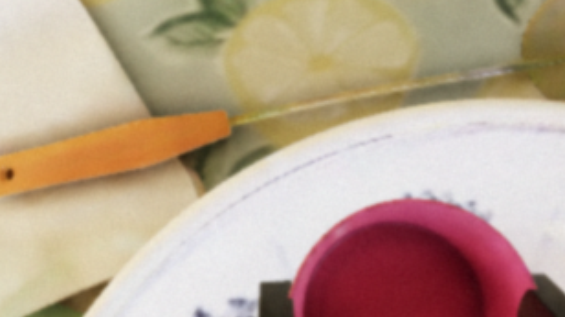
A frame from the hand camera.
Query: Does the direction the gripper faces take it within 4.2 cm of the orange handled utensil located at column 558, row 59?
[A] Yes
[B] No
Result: B
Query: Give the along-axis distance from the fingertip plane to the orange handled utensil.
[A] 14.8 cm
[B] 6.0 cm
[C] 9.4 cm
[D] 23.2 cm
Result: A
